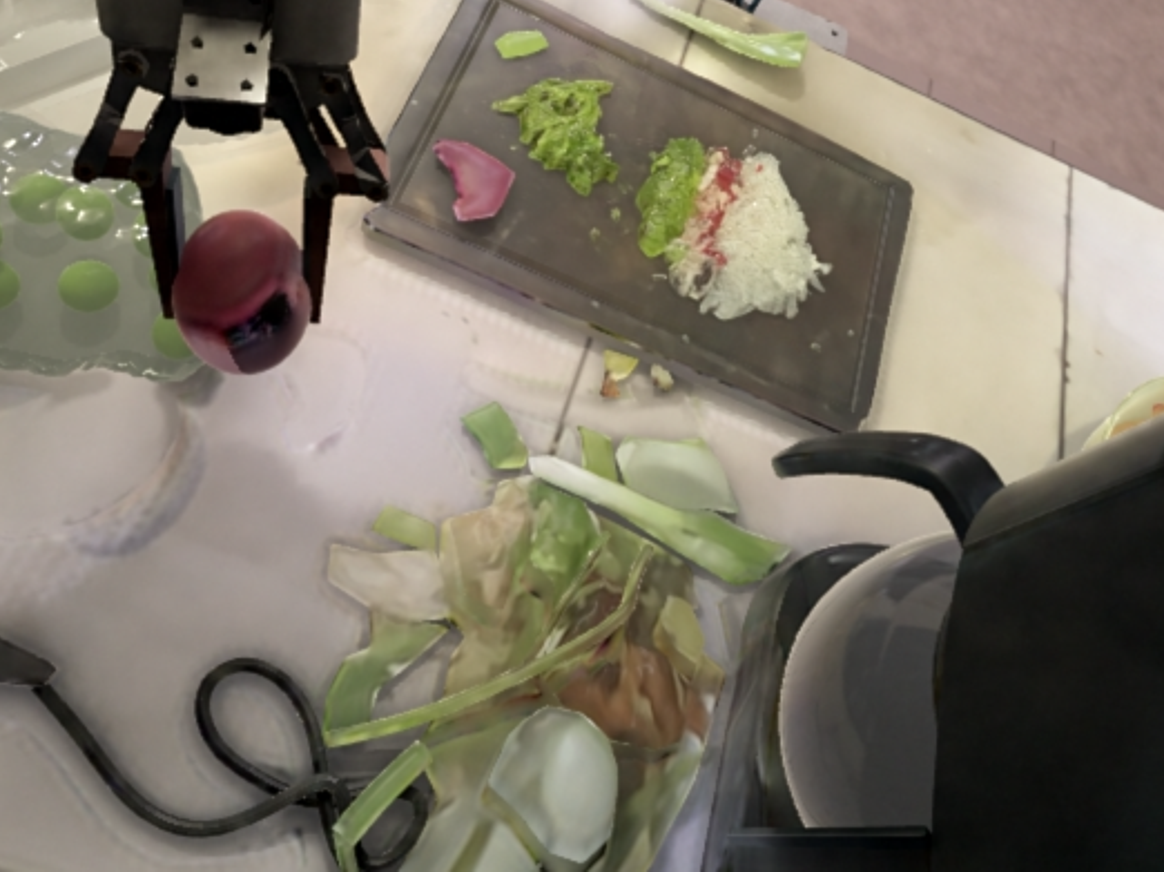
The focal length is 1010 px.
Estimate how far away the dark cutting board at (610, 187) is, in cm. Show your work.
Real span ~ 32.2 cm
Opposite edges: (408, 97), (889, 311)
Span in pixels = sqrt((889 - 408)**2 + (311 - 97)**2) = 526 px
Distance = focal length * real span / span in pixels = 1010 * 32.2 / 526 = 61.8 cm
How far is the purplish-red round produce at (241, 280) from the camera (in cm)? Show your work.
Real span ~ 6.7 cm
Opposite edges: (241, 210), (241, 374)
Span in pixels = 374 - 210 = 164 px
Distance = focal length * real span / span in pixels = 1010 * 6.7 / 164 = 41.3 cm
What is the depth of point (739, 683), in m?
0.504
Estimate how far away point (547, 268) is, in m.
0.567
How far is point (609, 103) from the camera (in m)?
0.634
